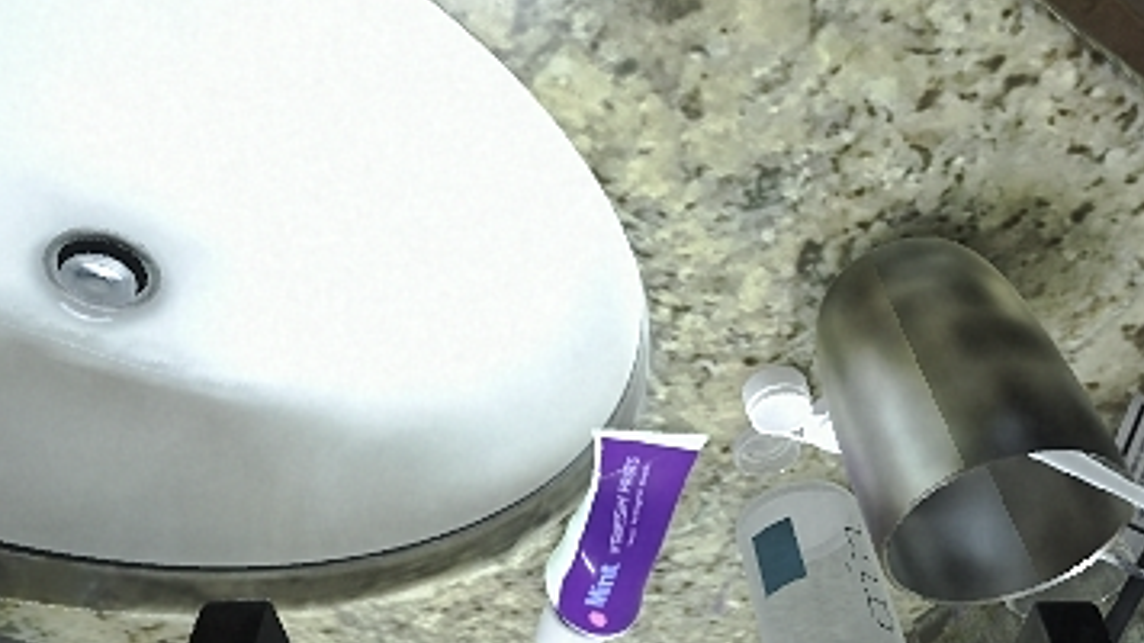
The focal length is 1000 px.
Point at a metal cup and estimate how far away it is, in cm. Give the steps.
Pixel: (936, 374)
Edge pixels: (872, 250), (1040, 587)
Size in the image = √((1040 - 872)² + (587 - 250)²) = 377 px
Physical size ≈ 12.7 cm
Depth = focal length × physical size / size in the image = 1000 × 12.7 / 377 = 33.7 cm
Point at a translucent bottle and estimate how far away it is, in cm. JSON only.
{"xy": [833, 631], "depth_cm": 40.2}
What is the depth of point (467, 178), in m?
0.481
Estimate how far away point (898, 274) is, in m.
0.346
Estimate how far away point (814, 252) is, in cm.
36.9
